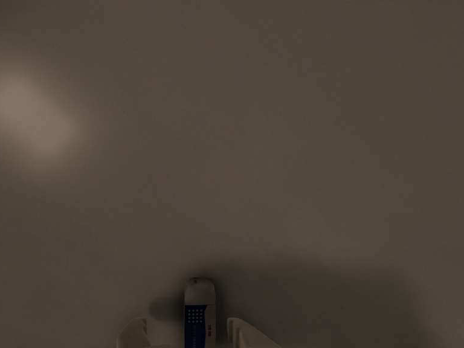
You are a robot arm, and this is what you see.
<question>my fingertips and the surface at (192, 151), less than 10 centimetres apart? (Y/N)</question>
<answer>Y.</answer>
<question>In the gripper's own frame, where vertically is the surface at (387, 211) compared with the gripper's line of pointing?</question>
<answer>Up 5.4 centimetres.</answer>
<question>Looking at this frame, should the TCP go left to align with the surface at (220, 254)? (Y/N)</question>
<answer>N.</answer>
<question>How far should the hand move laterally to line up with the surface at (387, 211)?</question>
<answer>Right 10.2 centimetres.</answer>
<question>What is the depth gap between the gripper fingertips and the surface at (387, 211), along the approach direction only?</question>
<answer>1.1 centimetres.</answer>
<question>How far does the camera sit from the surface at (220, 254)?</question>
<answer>19.7 centimetres.</answer>
